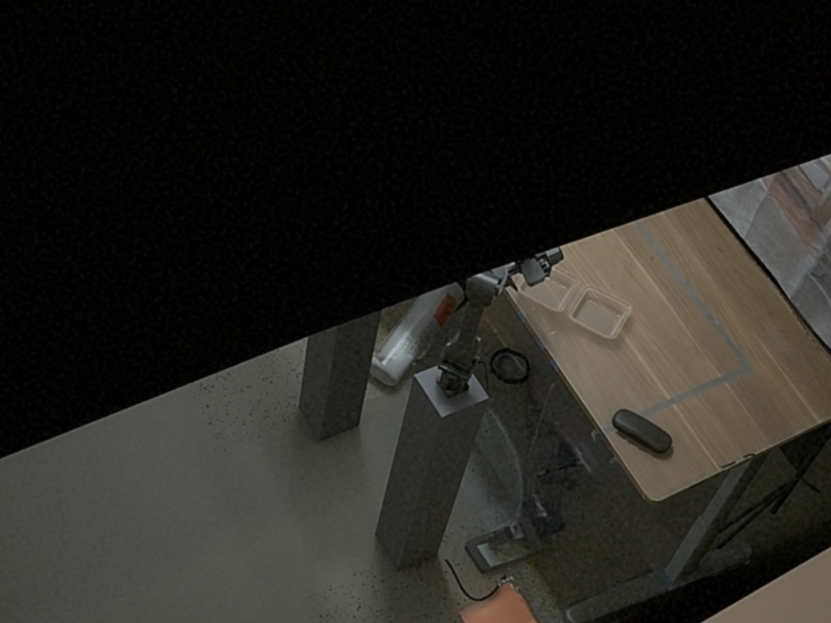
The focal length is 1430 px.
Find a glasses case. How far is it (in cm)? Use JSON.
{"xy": [654, 441], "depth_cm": 361.4}
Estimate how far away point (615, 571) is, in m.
4.432
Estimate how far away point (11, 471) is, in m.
4.203
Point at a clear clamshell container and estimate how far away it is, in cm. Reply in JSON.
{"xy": [569, 294], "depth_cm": 382.2}
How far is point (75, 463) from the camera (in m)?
4.260
